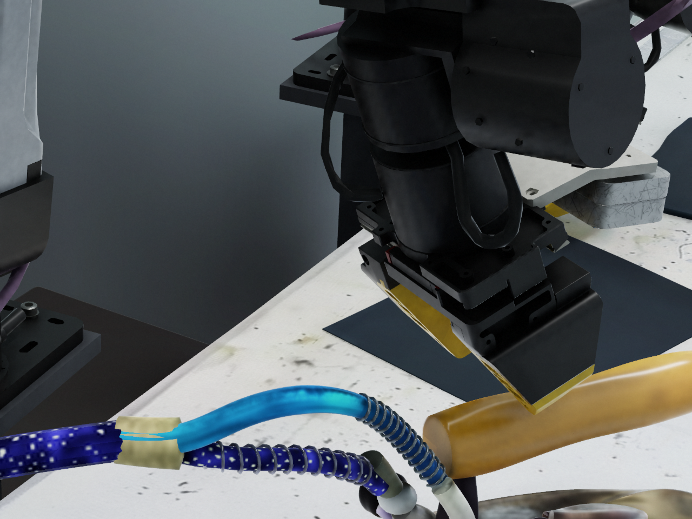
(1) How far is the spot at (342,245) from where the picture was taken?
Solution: 1422mm
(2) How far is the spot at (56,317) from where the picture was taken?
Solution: 1293mm
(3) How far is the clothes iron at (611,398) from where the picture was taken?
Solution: 1036mm
